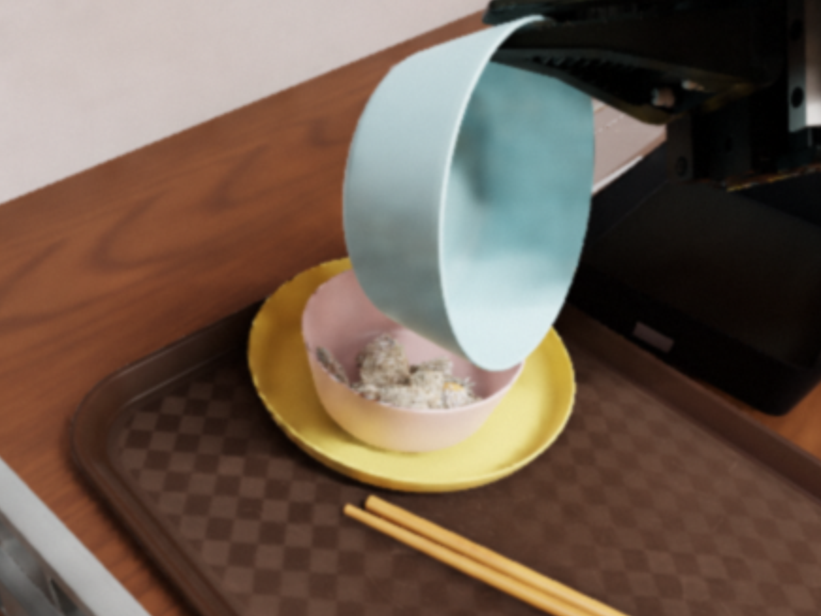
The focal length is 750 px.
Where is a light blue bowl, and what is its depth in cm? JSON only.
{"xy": [477, 268], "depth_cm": 31.6}
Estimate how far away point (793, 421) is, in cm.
45.1
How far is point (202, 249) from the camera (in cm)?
52.9
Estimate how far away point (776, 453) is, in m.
0.41
